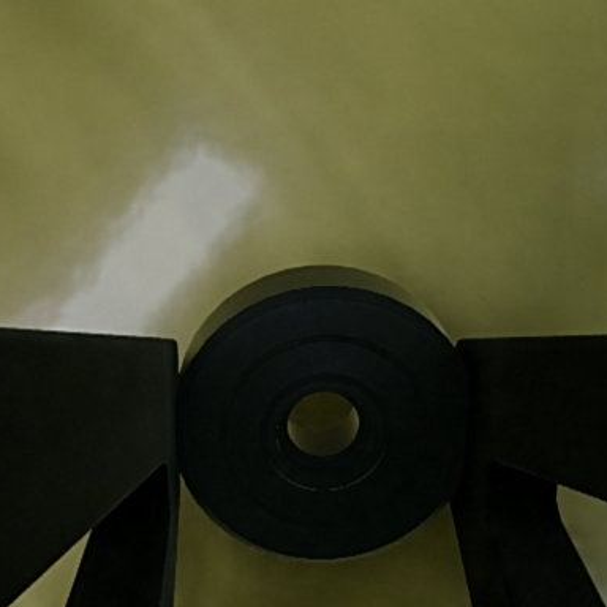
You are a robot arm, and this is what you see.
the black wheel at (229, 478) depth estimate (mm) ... 83
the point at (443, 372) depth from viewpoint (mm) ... 81
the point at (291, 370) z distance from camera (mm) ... 81
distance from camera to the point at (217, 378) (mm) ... 80
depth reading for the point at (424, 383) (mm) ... 81
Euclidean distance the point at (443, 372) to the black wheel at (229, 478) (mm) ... 21
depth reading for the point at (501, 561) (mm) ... 73
